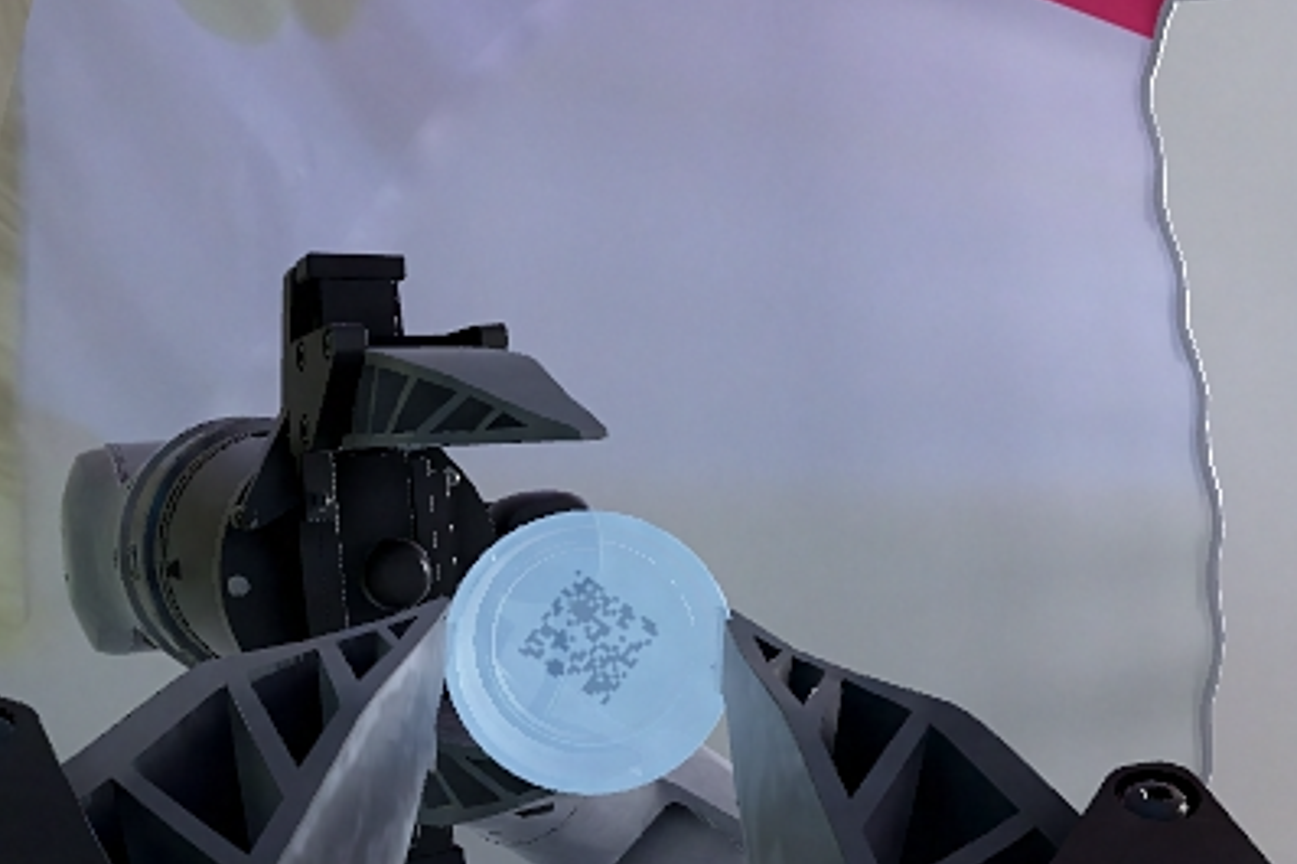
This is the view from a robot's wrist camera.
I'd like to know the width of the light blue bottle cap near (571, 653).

Around 1.2 inches across.

